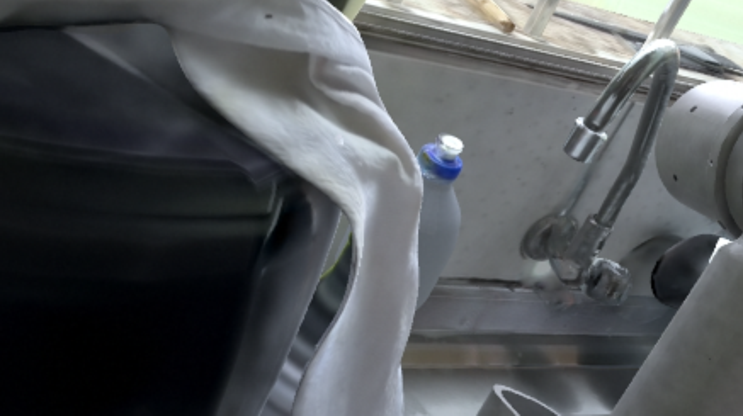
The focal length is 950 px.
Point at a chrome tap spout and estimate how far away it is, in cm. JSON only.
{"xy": [587, 140], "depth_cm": 58.8}
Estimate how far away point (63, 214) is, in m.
0.301
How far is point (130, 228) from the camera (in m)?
0.311
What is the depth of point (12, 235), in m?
0.293
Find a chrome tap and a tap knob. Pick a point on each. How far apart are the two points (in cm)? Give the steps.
Chrome tap: at (573, 260), depth ≈ 76.7 cm
Tap knob: at (604, 281), depth ≈ 77.8 cm
Gap in the image plane ≈ 3.2 cm
Depth gap = 77.8 - 76.7 = 1.1 cm
Total distance = √(gap in the image plane² + depth gap²) = √(3.2² + 1.1²) = 3.4 cm
